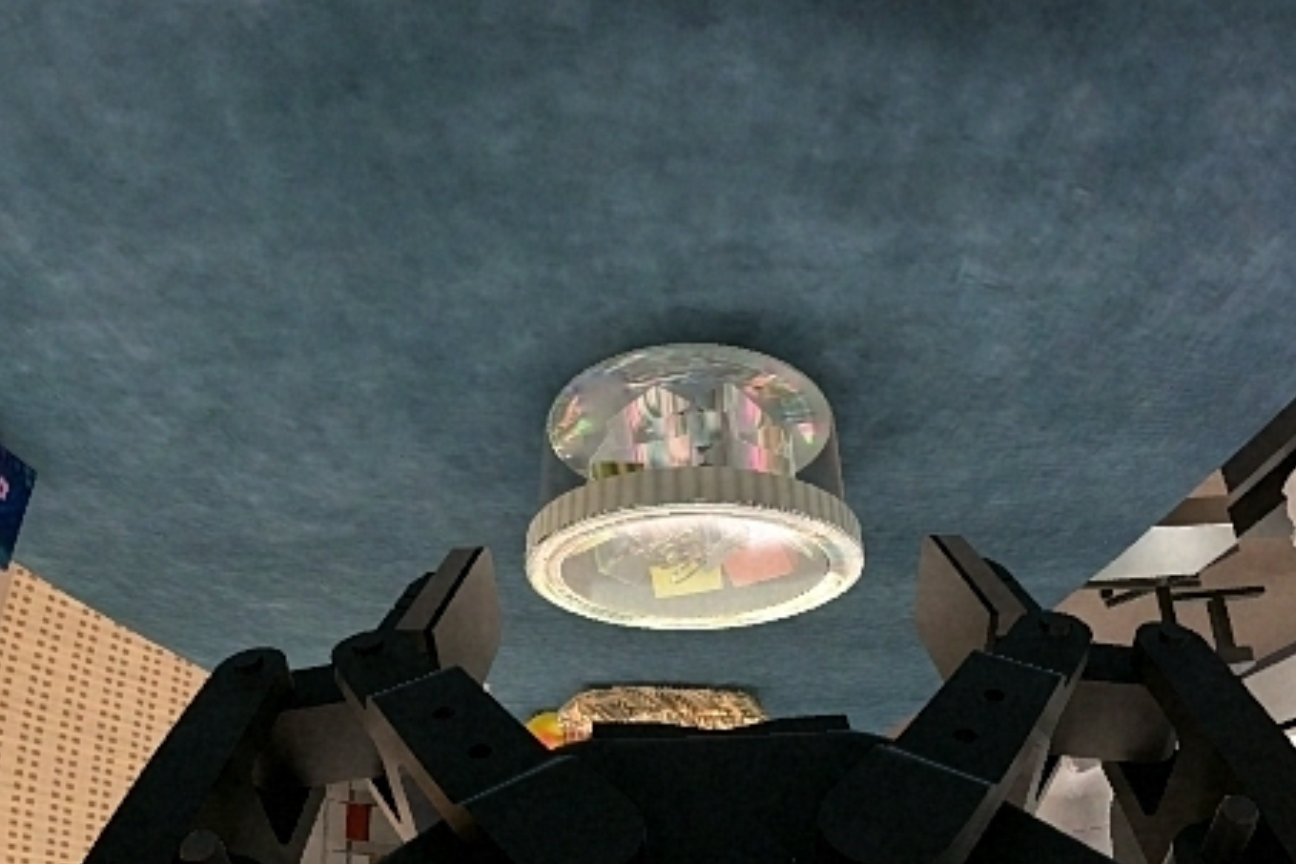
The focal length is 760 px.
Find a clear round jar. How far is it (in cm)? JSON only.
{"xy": [682, 393], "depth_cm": 20.8}
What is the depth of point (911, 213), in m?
0.17
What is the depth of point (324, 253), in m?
0.17
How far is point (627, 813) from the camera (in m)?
0.06
